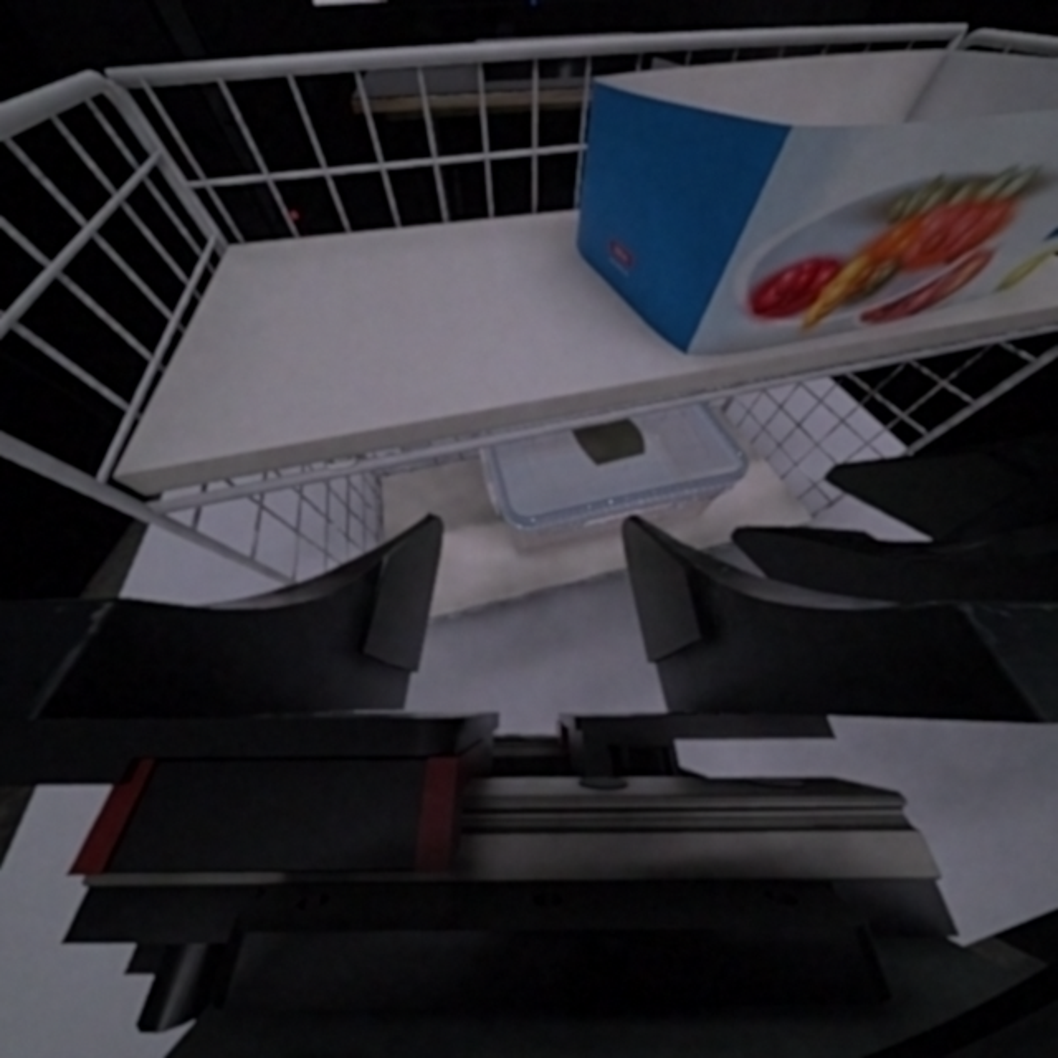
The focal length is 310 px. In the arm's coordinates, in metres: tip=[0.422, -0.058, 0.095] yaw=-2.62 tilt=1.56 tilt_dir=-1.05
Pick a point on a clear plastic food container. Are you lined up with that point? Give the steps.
Clear plastic food container: pixel (524, 539)
Going straight down, the gripper lands at: (530, 600)
Offset right in the image: about -0.004 m
Offset up in the image: about 0.033 m
Image right, in the arm's axes = (cos(yaw), sin(yaw)) = (cos(-2.62), sin(-2.62)) = (-0.867, -0.498)
Image up, in the arm's axes = (-sin(yaw), cos(yaw)) = (0.498, -0.867)
Move = offset right * image right + offset up * image up = -0.004 * (-0.867, -0.498) + 0.033 * (0.498, -0.867) = (0.020, -0.027) m
New position = tip + move = (0.422, -0.058) + (0.020, -0.027) = (0.442, -0.085) m
Length of the move = sqrt(0.020^2 + (-0.027)^2) = 0.034 m
Lined up (within 0.02 m)? 0.034 >= 0.02, so no
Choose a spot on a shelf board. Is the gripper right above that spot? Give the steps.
Shelf board: pixel (501, 286)
Going straight down, the gripper lands at: (530, 600)
Offset right in the image: about -0.011 m
Offset up in the image: about 0.080 m
Image right, in the arm's axes = (cos(yaw), sin(yaw)) = (cos(-2.62), sin(-2.62)) = (-0.867, -0.498)
Image up, in the arm's axes = (-sin(yaw), cos(yaw)) = (0.498, -0.867)
Move = offset right * image right + offset up * image up = -0.011 * (-0.867, -0.498) + 0.080 * (0.498, -0.867) = (0.049, -0.064) m
New position = tip + move = (0.422, -0.058) + (0.049, -0.064) = (0.471, -0.122) m
Length of the move = sqrt(0.049^2 + (-0.064)^2) = 0.081 m
Lined up (within 0.02 m)? 0.081 >= 0.02, so no
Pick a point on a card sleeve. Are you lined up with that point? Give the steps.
Card sleeve: pixel (840, 184)
Going straight down, the gripper lands at: (530, 600)
Offset right in the image: about 0.074 m
Offset up in the image: about 0.031 m
Image right, in the arm's axes = (cos(yaw), sin(yaw)) = (cos(-2.62), sin(-2.62)) = (-0.867, -0.498)
Image up, in the arm's axes = (-sin(yaw), cos(yaw)) = (0.498, -0.867)
Move = offset right * image right + offset up * image up = 0.074 * (-0.867, -0.498) + 0.031 * (0.498, -0.867) = (-0.049, -0.064) m
New position = tip + move = (0.422, -0.058) + (-0.049, -0.064) = (0.373, -0.122) m
Length of the move = sqrt((-0.049)^2 + (-0.064)^2) = 0.081 m
Lined up (within 0.02 m)? 0.081 >= 0.02, so no
